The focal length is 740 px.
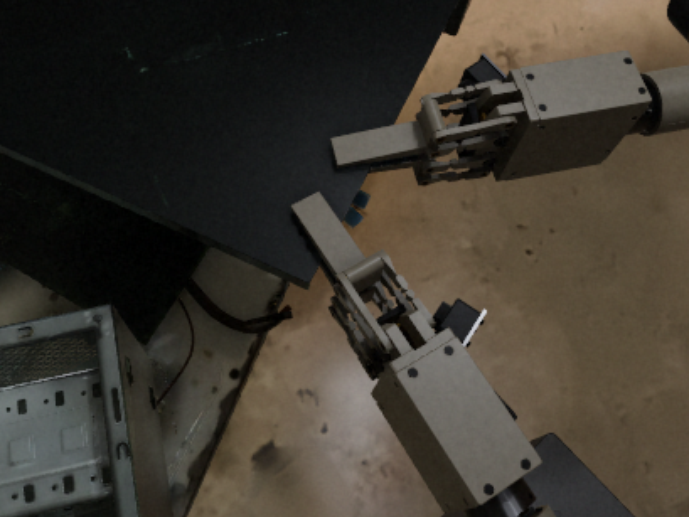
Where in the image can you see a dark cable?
[223,317]

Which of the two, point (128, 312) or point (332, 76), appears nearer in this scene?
point (332, 76)

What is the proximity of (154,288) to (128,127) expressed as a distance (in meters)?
0.25

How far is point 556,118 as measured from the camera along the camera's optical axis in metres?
0.45

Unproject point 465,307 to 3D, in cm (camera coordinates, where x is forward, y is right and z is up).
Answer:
(43.4, 7.0, -2.8)

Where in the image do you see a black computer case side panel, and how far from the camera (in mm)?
(174,15), 508 mm

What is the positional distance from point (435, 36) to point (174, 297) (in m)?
0.34

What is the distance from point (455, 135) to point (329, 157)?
8.2 centimetres

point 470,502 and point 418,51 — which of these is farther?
point 418,51

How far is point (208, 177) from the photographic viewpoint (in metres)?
0.46

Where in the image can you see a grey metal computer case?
(63, 443)

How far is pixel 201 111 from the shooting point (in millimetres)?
480

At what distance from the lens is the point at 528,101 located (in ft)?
1.49

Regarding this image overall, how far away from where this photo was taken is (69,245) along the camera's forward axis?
0.69 m

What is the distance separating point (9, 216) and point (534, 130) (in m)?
0.50

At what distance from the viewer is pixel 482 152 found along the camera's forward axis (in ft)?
1.62

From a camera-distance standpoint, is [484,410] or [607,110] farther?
[607,110]

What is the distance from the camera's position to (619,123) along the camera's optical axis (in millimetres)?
481

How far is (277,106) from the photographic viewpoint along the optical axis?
0.49m

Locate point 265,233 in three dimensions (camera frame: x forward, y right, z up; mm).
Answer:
(451, -49, 16)
